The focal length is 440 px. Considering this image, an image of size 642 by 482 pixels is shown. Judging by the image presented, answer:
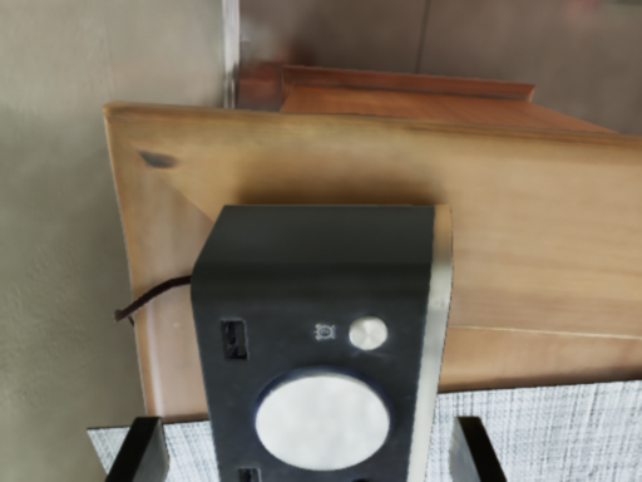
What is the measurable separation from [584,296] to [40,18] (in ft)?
0.993

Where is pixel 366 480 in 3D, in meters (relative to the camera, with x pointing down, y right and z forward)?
(0.079, 0.015, 0.145)

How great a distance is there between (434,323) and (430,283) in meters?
0.011

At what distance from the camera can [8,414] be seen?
232 mm

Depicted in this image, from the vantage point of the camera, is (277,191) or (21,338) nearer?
(277,191)

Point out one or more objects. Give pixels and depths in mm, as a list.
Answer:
- power cord (122, 314): 191 mm
- black box (295, 367): 125 mm

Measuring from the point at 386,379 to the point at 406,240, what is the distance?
0.135ft

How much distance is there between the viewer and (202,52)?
554 millimetres

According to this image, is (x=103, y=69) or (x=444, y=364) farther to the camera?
(x=103, y=69)

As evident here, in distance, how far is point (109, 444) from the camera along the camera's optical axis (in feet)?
0.738

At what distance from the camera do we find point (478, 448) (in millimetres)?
116

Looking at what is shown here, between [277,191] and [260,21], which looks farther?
[260,21]

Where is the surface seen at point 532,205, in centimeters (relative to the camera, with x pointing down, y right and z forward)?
(-1.4, 8.2, 17.1)

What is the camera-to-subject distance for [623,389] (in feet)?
0.675

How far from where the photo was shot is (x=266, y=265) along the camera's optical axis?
119mm

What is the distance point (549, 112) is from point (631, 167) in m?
0.445

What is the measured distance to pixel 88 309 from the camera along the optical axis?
1.016 ft

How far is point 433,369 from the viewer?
12.5cm
